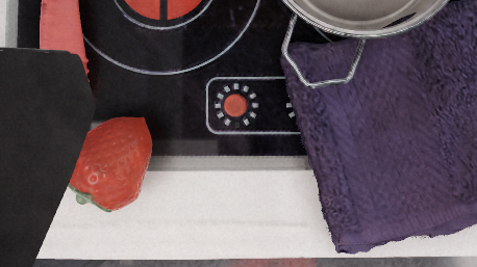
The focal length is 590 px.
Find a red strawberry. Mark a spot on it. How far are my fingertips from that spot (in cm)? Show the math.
Where the fingertips would meet: at (329, 77), depth ≈ 9.0 cm
Red strawberry: at (124, 162), depth ≈ 27.2 cm
Forward = object depth − fingertip depth = 27.2 − 9.0 = 18.2 cm
Right of the fingertips ≈ -8.6 cm
Down from the fingertips ≈ 4.9 cm
Total distance = √(forward² + right² + down²) = √(18.2² + (-8.6)² + 4.9²) = 20.7 cm
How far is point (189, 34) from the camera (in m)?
0.309
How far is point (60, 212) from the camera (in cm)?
30.7
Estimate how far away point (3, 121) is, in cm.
6.5
